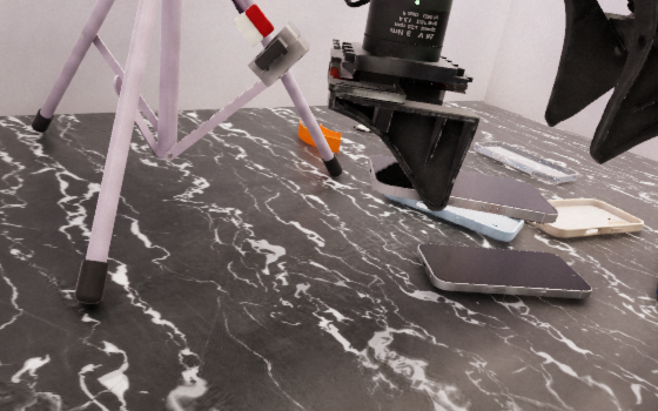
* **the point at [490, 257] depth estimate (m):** 0.493
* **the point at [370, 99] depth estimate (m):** 0.338
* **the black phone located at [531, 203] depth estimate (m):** 0.414
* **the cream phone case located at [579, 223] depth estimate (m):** 0.625
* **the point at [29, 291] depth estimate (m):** 0.355
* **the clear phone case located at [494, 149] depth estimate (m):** 0.870
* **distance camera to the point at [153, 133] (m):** 0.685
